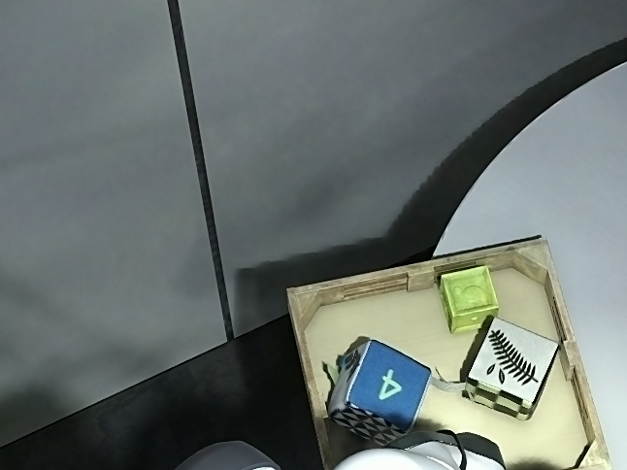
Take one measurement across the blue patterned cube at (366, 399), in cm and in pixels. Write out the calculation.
Physical size ≈ 10.7 cm
Opposite edges: (351, 431), (392, 348)
Size in the image = sqrt((392 - 351)^2 + (431 - 348)^2) = 93 px
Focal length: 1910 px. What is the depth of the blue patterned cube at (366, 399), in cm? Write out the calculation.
Distance = focal length * physical size / size in the image = 1910 * 10.7 / 93 = 219.8 cm
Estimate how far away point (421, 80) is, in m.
2.494
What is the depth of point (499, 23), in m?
2.456
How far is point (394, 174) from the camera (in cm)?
271.0
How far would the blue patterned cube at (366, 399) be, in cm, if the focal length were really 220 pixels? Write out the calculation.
Distance = focal length * physical size / size in the image = 220 * 10.7 / 93 = 25.3 cm
